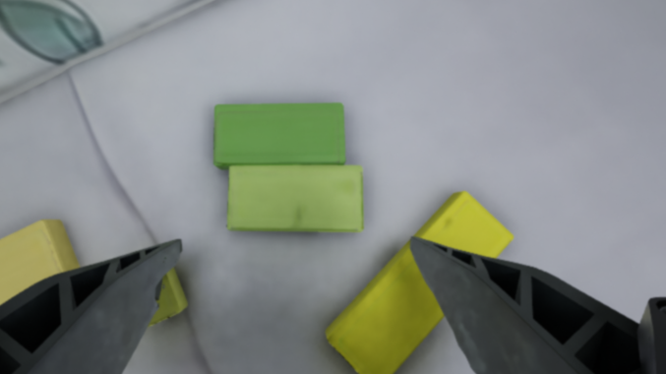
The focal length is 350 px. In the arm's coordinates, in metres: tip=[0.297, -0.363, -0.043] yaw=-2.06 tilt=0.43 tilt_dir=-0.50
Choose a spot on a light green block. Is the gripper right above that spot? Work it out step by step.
Light green block: at (277, 196)
Where the gripper would land: (296, 237)
Gap right in the picture ~ -0.008 m
Gap up in the picture ~ 0.019 m
Picture right, in the arm's axes = (cos(yaw), sin(yaw)) = (cos(-2.06), sin(-2.06)) = (-0.470, -0.883)
Picture up, in the arm's axes = (-sin(yaw), cos(yaw)) = (0.883, -0.470)
Move = gap right * picture right + gap up * picture up = -0.008 * (-0.470, -0.883) + 0.019 * (0.883, -0.470) = (0.021, -0.002) m
New position = tip + move = (0.297, -0.363) + (0.021, -0.002) = (0.318, -0.365) m
Distance to move = sqrt(0.021**2 + (-0.002)**2) = 0.021 m
Lined up (within 0.02 m)? 0.021 >= 0.02, so no
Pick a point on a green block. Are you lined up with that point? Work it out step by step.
Green block: at (283, 142)
Where the gripper would land: (296, 237)
Gap right in the picture ~ -0.005 m
Gap up in the picture ~ 0.044 m
Picture right, in the arm's axes = (cos(yaw), sin(yaw)) = (cos(-2.06), sin(-2.06)) = (-0.470, -0.883)
Picture up, in the arm's axes = (-sin(yaw), cos(yaw)) = (0.883, -0.470)
Move = gap right * picture right + gap up * picture up = -0.005 * (-0.470, -0.883) + 0.044 * (0.883, -0.470) = (0.041, -0.016) m
New position = tip + move = (0.297, -0.363) + (0.041, -0.016) = (0.338, -0.379) m
Distance to move = sqrt(0.041**2 + (-0.016)**2) = 0.044 m
Lined up (within 0.02 m)? 0.044 >= 0.02, so no
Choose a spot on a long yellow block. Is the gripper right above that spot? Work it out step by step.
Long yellow block: at (398, 306)
Where the gripper would land: (296, 237)
Gap right in the picture ~ 0.044 m
Gap up in the picture ~ -0.029 m
Picture right, in the arm's axes = (cos(yaw), sin(yaw)) = (cos(-2.06), sin(-2.06)) = (-0.470, -0.883)
Picture up, in the arm's axes = (-sin(yaw), cos(yaw)) = (0.883, -0.470)
Move = gap right * picture right + gap up * picture up = 0.044 * (-0.470, -0.883) + (-0.029) * (0.883, -0.470) = (-0.046, -0.025) m
New position = tip + move = (0.297, -0.363) + (-0.046, -0.025) = (0.251, -0.388) m
Distance to move = sqrt((-0.046)**2 + (-0.025)**2) = 0.052 m
Lined up (within 0.02 m)? 0.052 >= 0.02, so no
